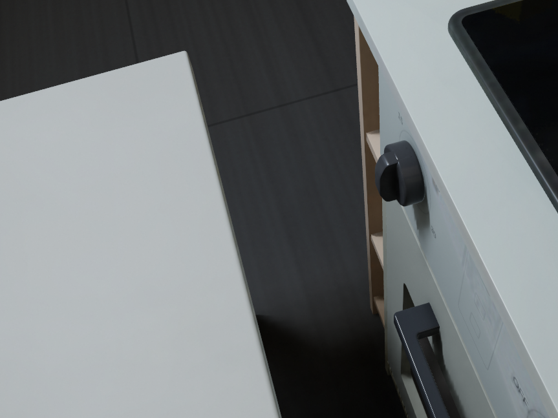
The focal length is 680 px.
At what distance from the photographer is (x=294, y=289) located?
925 millimetres

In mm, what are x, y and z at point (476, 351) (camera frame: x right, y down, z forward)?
(113, 82, 385)

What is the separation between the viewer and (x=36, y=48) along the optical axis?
128.9 cm

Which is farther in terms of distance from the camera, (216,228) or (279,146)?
(279,146)

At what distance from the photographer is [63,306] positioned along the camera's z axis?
449 mm

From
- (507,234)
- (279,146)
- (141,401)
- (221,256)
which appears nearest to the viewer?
(507,234)

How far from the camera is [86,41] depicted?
1281 mm

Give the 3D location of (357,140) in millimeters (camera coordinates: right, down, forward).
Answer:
(124, -107, 1057)

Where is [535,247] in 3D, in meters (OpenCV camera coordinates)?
(0.113, 0.017, 0.296)

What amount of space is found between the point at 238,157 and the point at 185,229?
608 millimetres

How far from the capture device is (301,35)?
3.970ft

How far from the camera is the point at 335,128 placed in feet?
3.531

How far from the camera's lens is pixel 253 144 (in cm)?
108.1

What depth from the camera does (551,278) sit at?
0.942 ft

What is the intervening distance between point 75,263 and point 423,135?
0.258 metres

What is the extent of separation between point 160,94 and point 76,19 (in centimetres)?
87.2

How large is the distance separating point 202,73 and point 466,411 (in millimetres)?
866

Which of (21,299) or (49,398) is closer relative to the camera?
(49,398)

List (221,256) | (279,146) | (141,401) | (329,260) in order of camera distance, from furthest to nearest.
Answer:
(279,146) > (329,260) > (221,256) > (141,401)

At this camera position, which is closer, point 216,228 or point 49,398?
point 49,398

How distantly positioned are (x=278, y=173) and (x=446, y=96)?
69.5 centimetres

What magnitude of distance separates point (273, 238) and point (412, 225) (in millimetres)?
531

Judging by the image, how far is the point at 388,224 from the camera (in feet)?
1.774
